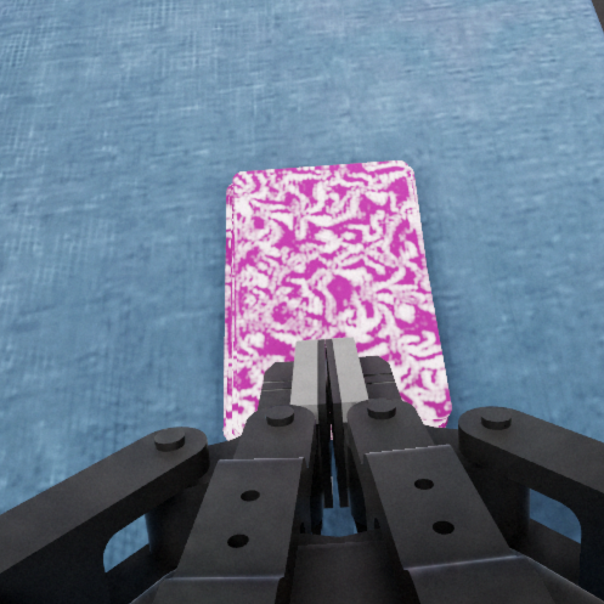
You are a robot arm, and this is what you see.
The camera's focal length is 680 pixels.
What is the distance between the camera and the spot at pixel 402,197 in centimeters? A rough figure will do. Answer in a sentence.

The spot at pixel 402,197 sits about 21 centimeters away.

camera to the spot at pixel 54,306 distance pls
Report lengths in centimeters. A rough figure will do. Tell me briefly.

Roughly 21 centimeters from the viewpoint.

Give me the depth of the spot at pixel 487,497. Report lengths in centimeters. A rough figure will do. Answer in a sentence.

The spot at pixel 487,497 sits about 11 centimeters away.

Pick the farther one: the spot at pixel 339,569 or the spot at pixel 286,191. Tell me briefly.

The spot at pixel 286,191.

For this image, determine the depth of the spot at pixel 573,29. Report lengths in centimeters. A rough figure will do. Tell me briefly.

About 25 centimeters from the camera.

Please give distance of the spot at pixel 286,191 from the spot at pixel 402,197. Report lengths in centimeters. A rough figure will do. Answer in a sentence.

It's about 4 centimeters.

